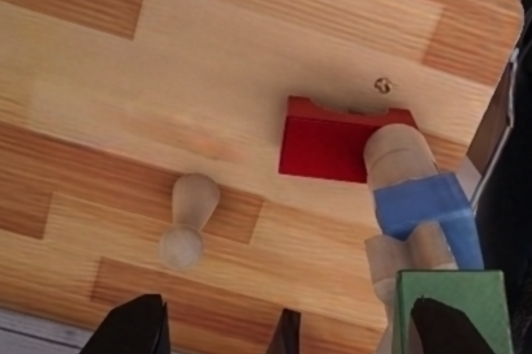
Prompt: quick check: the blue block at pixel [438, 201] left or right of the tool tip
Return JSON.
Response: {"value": "right"}

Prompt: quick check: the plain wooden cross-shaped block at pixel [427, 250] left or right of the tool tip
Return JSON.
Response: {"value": "right"}

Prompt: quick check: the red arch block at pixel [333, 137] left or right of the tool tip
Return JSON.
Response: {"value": "right"}

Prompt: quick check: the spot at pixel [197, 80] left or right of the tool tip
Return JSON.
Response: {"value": "left"}

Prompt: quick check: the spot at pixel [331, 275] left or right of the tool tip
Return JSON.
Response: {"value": "right"}

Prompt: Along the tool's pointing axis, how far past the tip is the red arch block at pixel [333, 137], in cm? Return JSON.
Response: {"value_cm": 15.3}

